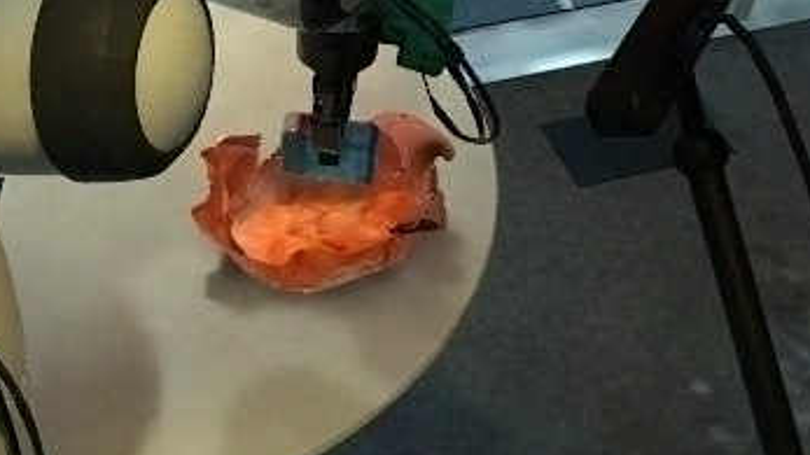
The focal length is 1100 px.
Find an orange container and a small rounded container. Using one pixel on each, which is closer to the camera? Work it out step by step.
Orange container: pixel (341, 218), depth ≈ 121.1 cm
Small rounded container: pixel (365, 173), depth ≈ 108.0 cm
Depths: 108.0 < 121.1
Closer to the camera: small rounded container
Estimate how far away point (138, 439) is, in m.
1.010
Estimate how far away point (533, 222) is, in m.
2.587
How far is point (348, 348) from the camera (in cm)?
108.5
